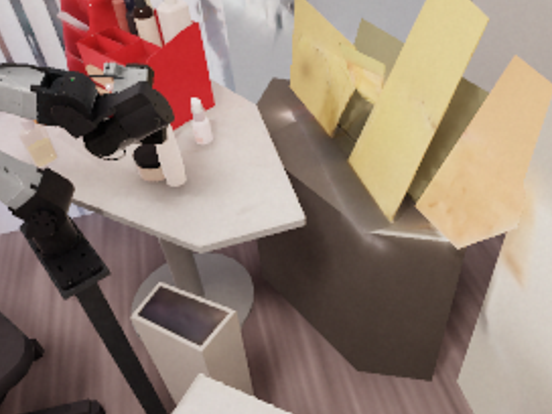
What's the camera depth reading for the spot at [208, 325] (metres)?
1.05 meters.

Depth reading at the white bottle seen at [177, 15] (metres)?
1.09 meters.

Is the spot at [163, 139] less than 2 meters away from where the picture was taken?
Yes.

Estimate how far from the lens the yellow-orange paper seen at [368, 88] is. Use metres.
1.21 meters.

